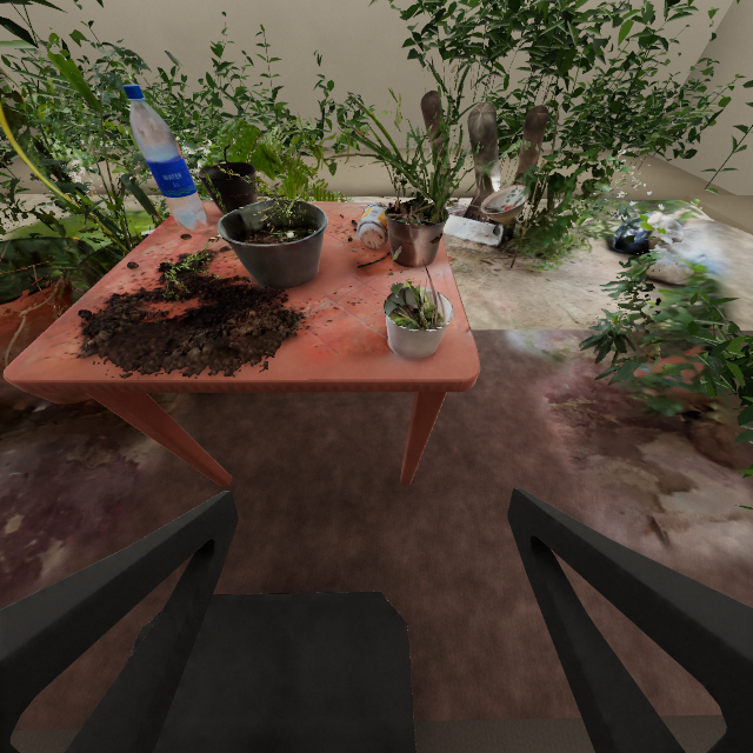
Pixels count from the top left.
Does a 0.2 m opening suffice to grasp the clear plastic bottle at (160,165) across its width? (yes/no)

yes

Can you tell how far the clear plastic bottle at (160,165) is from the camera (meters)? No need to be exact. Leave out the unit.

0.68

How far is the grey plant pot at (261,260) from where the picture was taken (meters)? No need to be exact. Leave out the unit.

0.56

